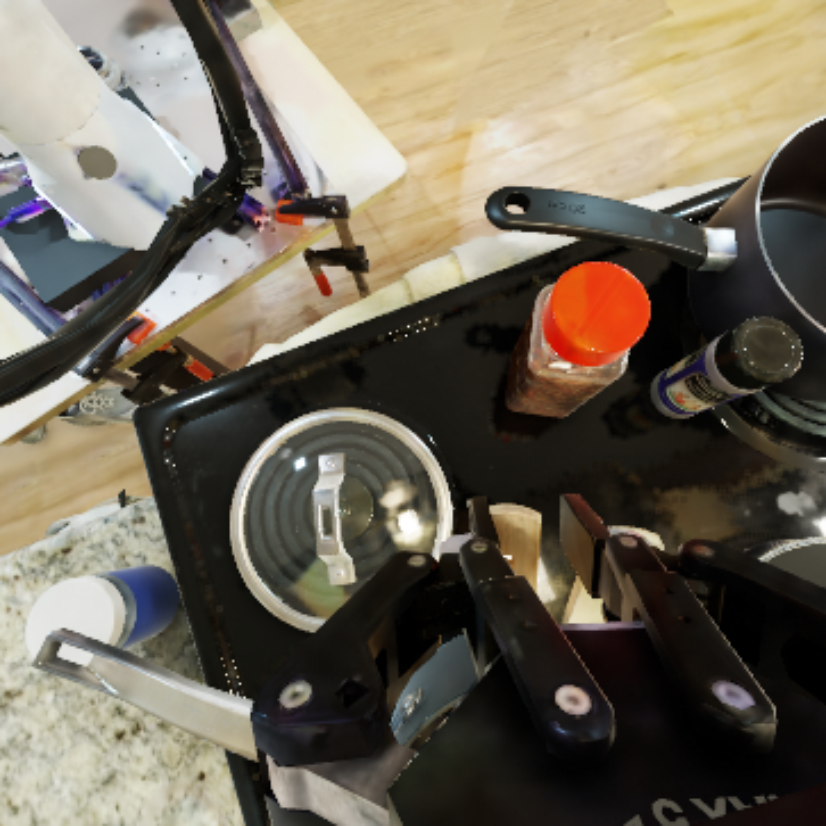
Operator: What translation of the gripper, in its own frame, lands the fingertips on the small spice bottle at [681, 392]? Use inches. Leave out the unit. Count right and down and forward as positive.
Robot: (6.3, -1.0, 6.7)
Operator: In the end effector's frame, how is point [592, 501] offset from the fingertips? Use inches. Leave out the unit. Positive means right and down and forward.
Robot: (3.9, 2.7, 6.9)
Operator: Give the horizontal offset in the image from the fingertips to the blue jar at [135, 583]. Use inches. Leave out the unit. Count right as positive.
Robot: -11.1
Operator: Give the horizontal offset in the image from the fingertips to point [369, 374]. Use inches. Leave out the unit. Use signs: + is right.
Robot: -3.6
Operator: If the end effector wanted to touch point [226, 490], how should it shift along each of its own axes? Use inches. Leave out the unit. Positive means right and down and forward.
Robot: (-8.3, 2.3, 7.2)
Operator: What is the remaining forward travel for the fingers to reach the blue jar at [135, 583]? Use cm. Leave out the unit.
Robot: 15.7
